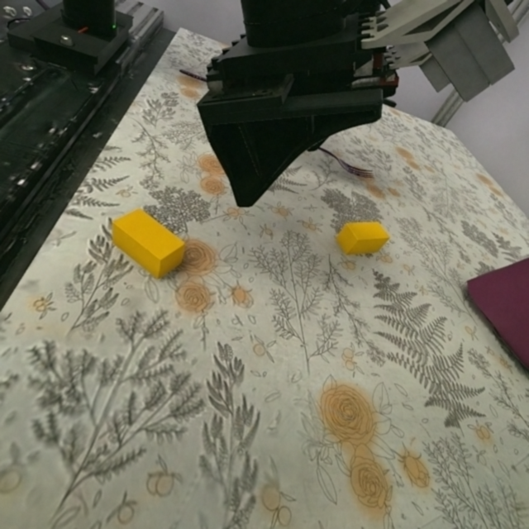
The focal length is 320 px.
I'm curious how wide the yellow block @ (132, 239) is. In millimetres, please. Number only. 35
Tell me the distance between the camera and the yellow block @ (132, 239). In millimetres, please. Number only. 235
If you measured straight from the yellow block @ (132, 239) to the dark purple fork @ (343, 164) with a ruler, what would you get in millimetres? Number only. 317
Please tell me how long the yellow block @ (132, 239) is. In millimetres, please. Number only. 57
